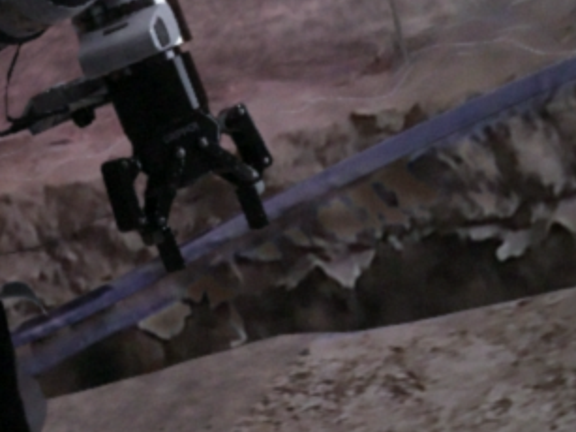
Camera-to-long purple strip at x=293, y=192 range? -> 2.2 m.
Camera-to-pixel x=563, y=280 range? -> 2.3 m.
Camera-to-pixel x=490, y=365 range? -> 1.5 m.
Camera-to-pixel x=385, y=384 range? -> 1.5 m.
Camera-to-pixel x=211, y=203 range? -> 2.3 m.
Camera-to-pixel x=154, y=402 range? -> 1.6 m.
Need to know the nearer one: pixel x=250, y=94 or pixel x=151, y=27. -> Should be pixel x=151, y=27.
